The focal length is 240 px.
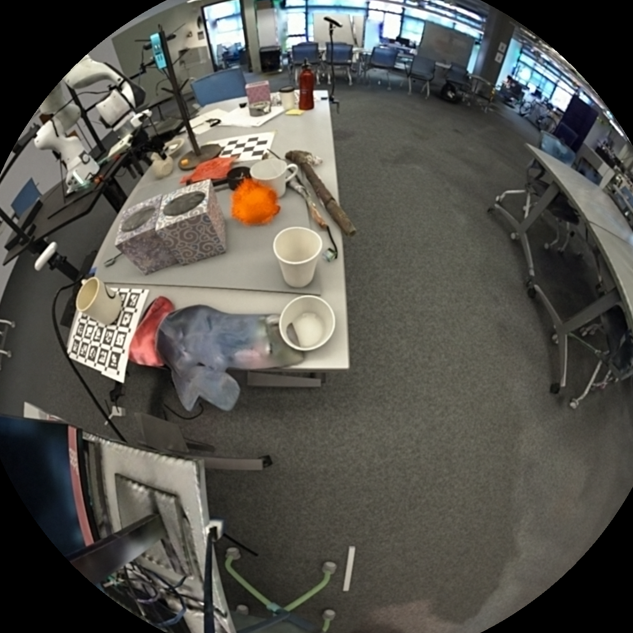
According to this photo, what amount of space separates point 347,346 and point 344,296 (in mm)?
95

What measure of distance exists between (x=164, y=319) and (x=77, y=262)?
2.384 m

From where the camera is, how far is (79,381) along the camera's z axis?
1.092m

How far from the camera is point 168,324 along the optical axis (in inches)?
15.81

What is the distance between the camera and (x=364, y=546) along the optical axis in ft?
2.560

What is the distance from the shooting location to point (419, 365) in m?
1.129

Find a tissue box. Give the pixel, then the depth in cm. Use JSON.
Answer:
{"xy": [179, 216], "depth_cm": 37.2}

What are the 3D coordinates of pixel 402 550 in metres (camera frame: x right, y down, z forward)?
(0.416, 1.163, 0.752)

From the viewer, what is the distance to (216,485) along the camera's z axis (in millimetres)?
916

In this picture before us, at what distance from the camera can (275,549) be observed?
0.782 metres

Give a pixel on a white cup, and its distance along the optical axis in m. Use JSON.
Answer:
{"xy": [293, 256], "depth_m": 0.455}

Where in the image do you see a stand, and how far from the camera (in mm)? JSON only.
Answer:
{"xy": [202, 155], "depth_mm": 670}

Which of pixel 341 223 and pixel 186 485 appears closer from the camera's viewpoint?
pixel 186 485

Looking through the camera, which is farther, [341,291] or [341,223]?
[341,223]

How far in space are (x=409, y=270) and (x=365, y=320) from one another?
16.99 inches

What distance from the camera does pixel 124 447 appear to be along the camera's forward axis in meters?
0.338

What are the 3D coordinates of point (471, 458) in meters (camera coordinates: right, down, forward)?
(0.789, 0.735, 0.921)

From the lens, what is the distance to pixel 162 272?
0.484 metres

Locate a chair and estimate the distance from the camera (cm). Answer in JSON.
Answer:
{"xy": [325, 569], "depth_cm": 69.1}

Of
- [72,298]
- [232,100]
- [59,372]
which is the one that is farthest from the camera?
[59,372]

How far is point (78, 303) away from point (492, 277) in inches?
78.33

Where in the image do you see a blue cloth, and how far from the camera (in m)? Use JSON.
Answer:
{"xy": [194, 330], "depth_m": 0.398}
